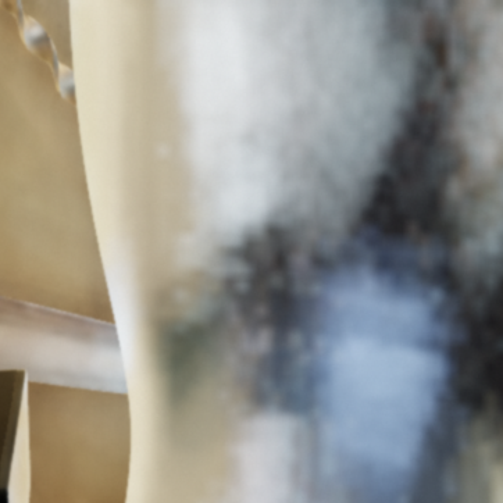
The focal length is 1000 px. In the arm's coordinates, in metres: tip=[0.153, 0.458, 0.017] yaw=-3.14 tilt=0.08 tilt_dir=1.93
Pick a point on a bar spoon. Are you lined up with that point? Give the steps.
Bar spoon: at (45, 47)
Spot straight below the gripper: (259, 345)
Gap right in the image ≈ -0.039 m
Gap up in the image ≈ 0.053 m
Image right, in the arm's axes = (cos(yaw), sin(yaw)) = (cos(-3.14), sin(-3.14)) = (-1.000, -0.002)
Image up, in the arm's axes = (-sin(yaw), cos(yaw)) = (0.002, -1.000)
Move = gap right * image right + gap up * image up = -0.039 * (-1.000, -0.002) + 0.053 * (0.002, -1.000) = (0.039, -0.053) m
Goal = tip + move = (0.153, 0.458) + (0.039, -0.053) = (0.192, 0.405) m
Distance to move = sqrt(0.039^2 + (-0.053)^2) = 0.066 m
Lined up (within 0.02 m)? 0.066 >= 0.02, so no
